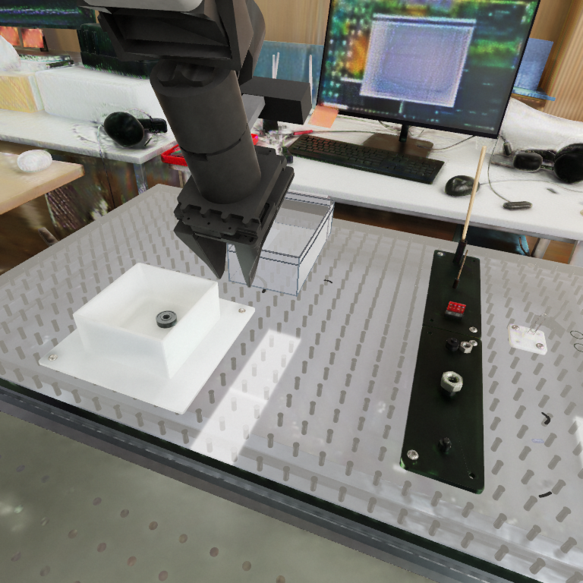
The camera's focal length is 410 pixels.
* **the spot at pixel (x=123, y=310) depth estimate:** 49.1 centimetres
* **relative depth the keyboard at pixel (x=415, y=168) wrt the white container at pixel (x=209, y=325):** 63.3 centimetres
* **sensor-to-small white square plate at pixel (x=528, y=338) distance:** 49.6 centimetres
